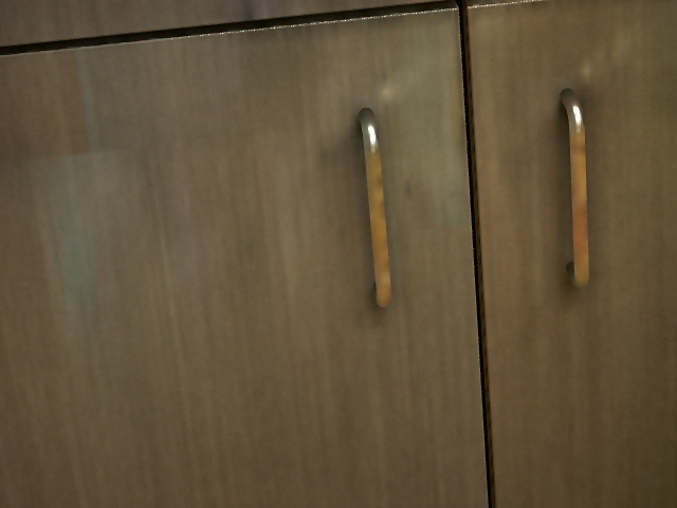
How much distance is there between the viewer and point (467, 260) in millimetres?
1033

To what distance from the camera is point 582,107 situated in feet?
3.283

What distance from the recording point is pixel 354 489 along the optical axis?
3.573 ft

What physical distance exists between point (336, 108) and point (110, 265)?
15.1 cm

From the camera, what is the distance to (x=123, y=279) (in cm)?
102.2

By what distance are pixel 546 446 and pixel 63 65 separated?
0.356 m

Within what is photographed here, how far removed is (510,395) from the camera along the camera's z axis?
1071 millimetres

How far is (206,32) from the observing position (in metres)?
0.971

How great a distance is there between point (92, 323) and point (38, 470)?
0.099m

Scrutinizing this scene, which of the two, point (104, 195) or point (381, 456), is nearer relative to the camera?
point (104, 195)

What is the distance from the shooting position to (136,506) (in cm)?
108.3

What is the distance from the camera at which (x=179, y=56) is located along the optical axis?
0.972m

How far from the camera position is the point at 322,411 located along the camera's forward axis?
3.497 ft

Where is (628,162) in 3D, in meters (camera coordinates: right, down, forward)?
(0.157, -0.050, 1.016)

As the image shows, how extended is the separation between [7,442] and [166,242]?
6.02 inches

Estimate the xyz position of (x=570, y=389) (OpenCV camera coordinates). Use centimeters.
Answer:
(13.3, 7.8, 107.2)

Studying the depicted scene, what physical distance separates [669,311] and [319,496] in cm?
22.8

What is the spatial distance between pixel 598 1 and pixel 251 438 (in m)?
0.315

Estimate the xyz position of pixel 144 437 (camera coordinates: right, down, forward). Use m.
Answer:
(-0.110, 0.104, 1.064)
